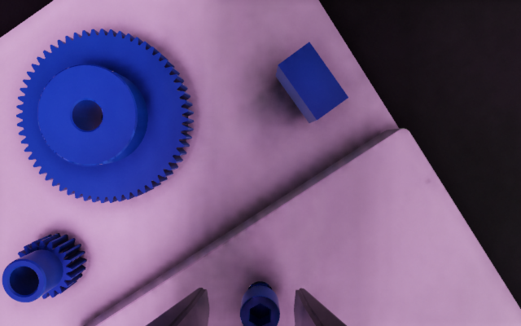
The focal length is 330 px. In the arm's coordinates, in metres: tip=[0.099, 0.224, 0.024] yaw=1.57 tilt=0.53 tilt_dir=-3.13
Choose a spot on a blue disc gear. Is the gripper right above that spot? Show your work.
Blue disc gear: pixel (133, 94)
Going straight down, the gripper lands at: (252, 289)
Error right in the image ≈ -0.039 m
Error up in the image ≈ 0.066 m
Image right, in the arm's axes = (cos(yaw), sin(yaw)) = (cos(1.57), sin(1.57)) = (0.001, 1.000)
Image up, in the arm's axes = (-sin(yaw), cos(yaw)) = (-1.000, 0.001)
Move = error right × image right + error up × image up = -0.039 × (0.001, 1.000) + 0.066 × (-1.000, 0.001) = (-0.066, -0.039) m
Target = tip + move = (0.099, 0.224) + (-0.066, -0.039) = (0.033, 0.185) m
Distance to move = √((-0.066)² + (-0.039)²) = 0.077 m
Lined up (within 0.02 m)? 0.077 ≥ 0.02, so no
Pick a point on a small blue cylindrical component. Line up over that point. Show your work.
Small blue cylindrical component: pixel (46, 264)
Going straight down, the gripper lands at: (252, 289)
Error right in the image ≈ -0.072 m
Error up in the image ≈ 0.008 m
Image right, in the arm's axes = (cos(yaw), sin(yaw)) = (cos(1.57), sin(1.57)) = (0.001, 1.000)
Image up, in the arm's axes = (-sin(yaw), cos(yaw)) = (-1.000, 0.001)
Move = error right × image right + error up × image up = -0.072 × (0.001, 1.000) + 0.008 × (-1.000, 0.001) = (-0.008, -0.072) m
Target = tip + move = (0.099, 0.224) + (-0.008, -0.072) = (0.091, 0.152) m
Distance to move = √((-0.008)² + (-0.072)²) = 0.072 m
Lined up before the move (within 0.02 m)? 0.072 ≥ 0.02, so no
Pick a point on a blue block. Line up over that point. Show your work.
Blue block: pixel (304, 89)
Going straight down, the gripper lands at: (252, 289)
Error right in the image ≈ 0.017 m
Error up in the image ≈ 0.066 m
Image right, in the arm's axes = (cos(yaw), sin(yaw)) = (cos(1.57), sin(1.57)) = (0.001, 1.000)
Image up, in the arm's axes = (-sin(yaw), cos(yaw)) = (-1.000, 0.001)
Move = error right × image right + error up × image up = 0.017 × (0.001, 1.000) + 0.066 × (-1.000, 0.001) = (-0.066, 0.017) m
Target = tip + move = (0.099, 0.224) + (-0.066, 0.017) = (0.033, 0.241) m
Distance to move = √((-0.066)² + 0.017²) = 0.068 m
Lined up before the move (within 0.02 m)? 0.068 ≥ 0.02, so no
